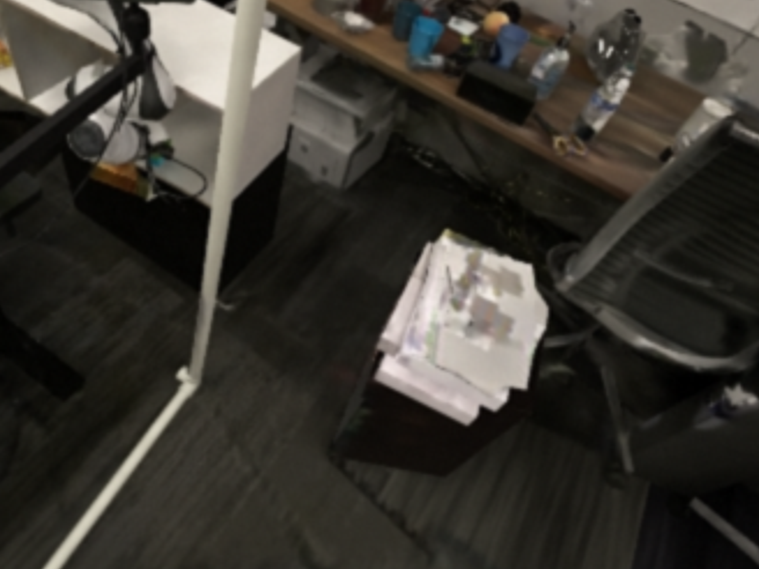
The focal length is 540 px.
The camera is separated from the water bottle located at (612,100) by 1.25 meters.
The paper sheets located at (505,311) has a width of 0.23 meters.
